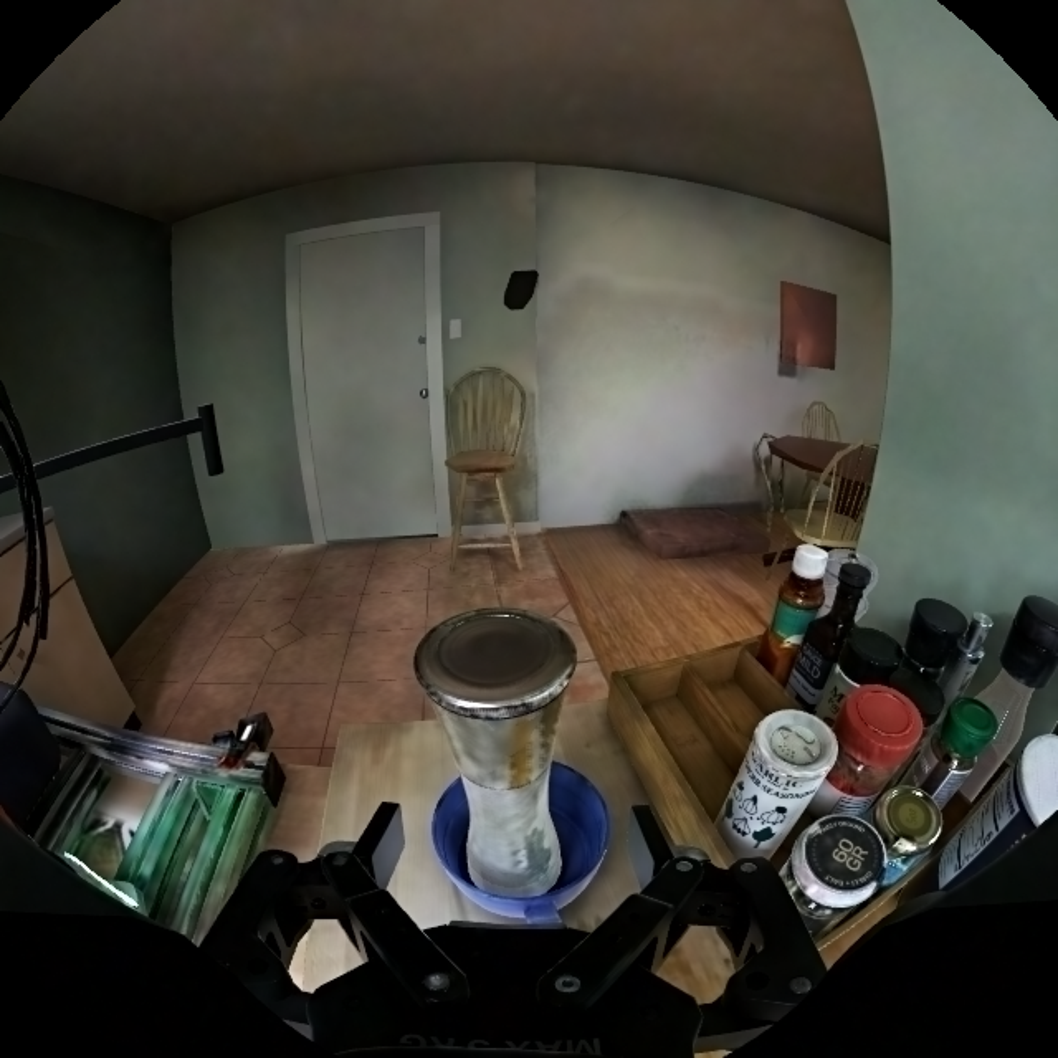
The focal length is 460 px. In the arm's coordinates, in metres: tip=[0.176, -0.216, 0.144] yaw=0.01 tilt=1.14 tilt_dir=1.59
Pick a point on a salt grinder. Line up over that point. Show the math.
Salt grinder: at (506, 837)
Going straight down, the gripper lands at: (524, 910)
Gap right in the picture: about -0.007 m
Gap up in the picture: about 0.018 m
Picture right, in the arm's axes = (cos(yaw), sin(yaw)) = (cos(0.01), sin(0.01)) = (1.000, 0.010)
Picture up, in the arm's axes = (-sin(yaw), cos(yaw)) = (-0.010, 1.000)
Move = gap right * picture right + gap up * picture up = -0.007 * (1.000, 0.010) + 0.018 * (-0.010, 1.000) = (-0.007, 0.018) m
Goal = tip + move = (0.176, -0.216) + (-0.007, 0.018) = (0.169, -0.198) m
Distance to move = sqrt((-0.007)^2 + 0.018^2) = 0.019 m
Lined up to begin with (within 0.02 m)? 0.019 < 0.02, so yes
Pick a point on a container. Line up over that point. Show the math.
Container: at (799, 771)
Going straight down, the gripper lands at: (524, 910)
Gap right in the picture: about 0.139 m
Gap up in the picture: about 0.014 m
Picture right, in the arm's axes = (cos(yaw), sin(yaw)) = (cos(0.01), sin(0.01)) = (1.000, 0.010)
Picture up, in the arm's axes = (-sin(yaw), cos(yaw)) = (-0.010, 1.000)
Move = gap right * picture right + gap up * picture up = 0.139 * (1.000, 0.010) + 0.014 * (-0.010, 1.000) = (0.139, 0.015) m
Goal = tip + move = (0.176, -0.216) + (0.139, 0.015) = (0.315, -0.201) m
Distance to move = sqrt(0.139^2 + 0.015^2) = 0.140 m
Lined up to begin with (within 0.02 m)? 0.140 >= 0.02, so no
